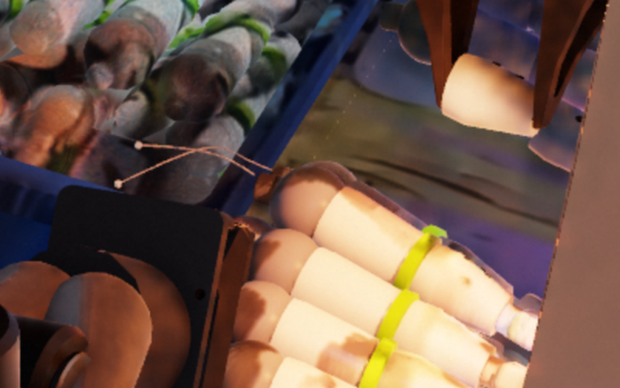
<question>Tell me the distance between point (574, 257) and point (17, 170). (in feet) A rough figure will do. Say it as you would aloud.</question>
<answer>two feet</answer>
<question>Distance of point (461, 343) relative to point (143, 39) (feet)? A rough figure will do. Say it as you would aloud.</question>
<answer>one foot</answer>
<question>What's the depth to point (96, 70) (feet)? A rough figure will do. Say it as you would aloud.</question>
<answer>six feet</answer>
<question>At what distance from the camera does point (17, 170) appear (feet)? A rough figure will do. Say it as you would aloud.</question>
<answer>five feet</answer>
